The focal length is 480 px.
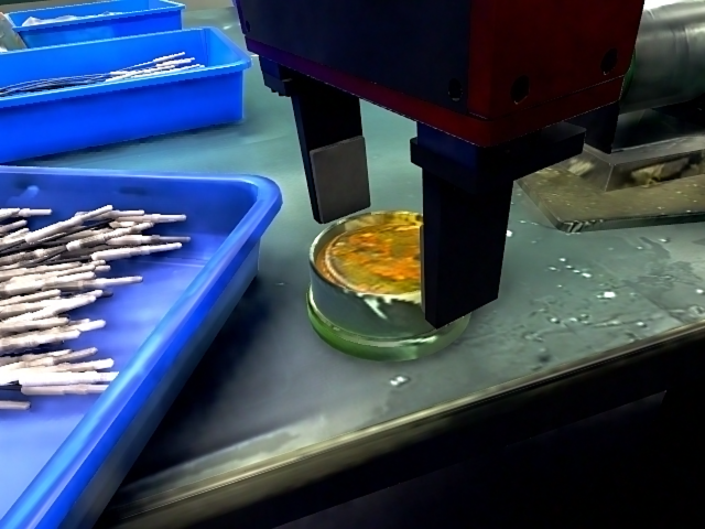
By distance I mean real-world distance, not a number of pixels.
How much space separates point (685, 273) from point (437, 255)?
0.15 metres

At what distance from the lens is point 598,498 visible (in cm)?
89.5

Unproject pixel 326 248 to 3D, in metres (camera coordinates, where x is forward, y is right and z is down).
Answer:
(0.217, -0.012, -0.007)

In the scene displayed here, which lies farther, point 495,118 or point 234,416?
point 234,416

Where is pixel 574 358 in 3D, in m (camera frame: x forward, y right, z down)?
(0.188, 0.086, 0.037)

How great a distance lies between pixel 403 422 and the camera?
6.57 inches

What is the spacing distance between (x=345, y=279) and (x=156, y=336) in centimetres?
7.5

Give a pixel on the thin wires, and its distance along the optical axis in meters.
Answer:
[119,73], 0.539 meters

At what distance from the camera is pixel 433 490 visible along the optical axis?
928 mm

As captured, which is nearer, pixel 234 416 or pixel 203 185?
pixel 234 416

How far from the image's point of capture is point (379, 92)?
12.8 centimetres

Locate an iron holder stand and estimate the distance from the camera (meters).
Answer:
(658, 202), 0.272 meters

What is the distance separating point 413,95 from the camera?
115 millimetres

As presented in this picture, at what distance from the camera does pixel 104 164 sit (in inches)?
15.49

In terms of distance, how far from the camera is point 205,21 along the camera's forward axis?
42.84 inches

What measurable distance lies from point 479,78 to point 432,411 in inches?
4.56

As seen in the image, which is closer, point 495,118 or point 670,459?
point 495,118

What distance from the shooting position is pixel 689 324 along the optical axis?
0.20m

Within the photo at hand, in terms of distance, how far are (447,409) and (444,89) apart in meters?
0.11
